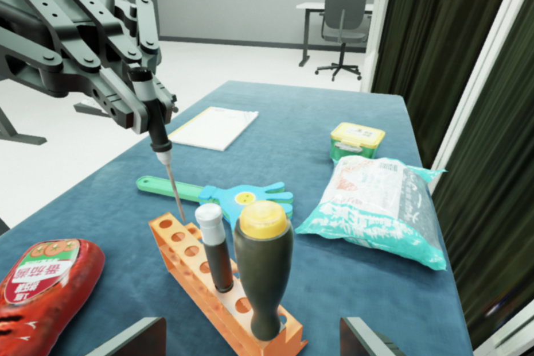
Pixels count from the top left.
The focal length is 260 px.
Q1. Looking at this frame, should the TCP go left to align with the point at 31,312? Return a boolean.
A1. true

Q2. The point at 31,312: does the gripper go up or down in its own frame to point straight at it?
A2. It's down.

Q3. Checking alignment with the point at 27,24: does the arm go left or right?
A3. From what I can see, left.

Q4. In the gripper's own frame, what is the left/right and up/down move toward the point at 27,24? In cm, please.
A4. Move the gripper 13.9 centimeters to the left and 16.4 centimeters up.

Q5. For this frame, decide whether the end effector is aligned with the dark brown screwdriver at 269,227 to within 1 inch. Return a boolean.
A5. false

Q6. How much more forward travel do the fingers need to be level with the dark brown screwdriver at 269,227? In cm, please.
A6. 1.6 centimeters more.

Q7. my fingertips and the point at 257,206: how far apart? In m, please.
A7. Roughly 0.061 meters.

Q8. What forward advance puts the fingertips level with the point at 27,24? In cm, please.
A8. About 4.1 centimeters, forward only.

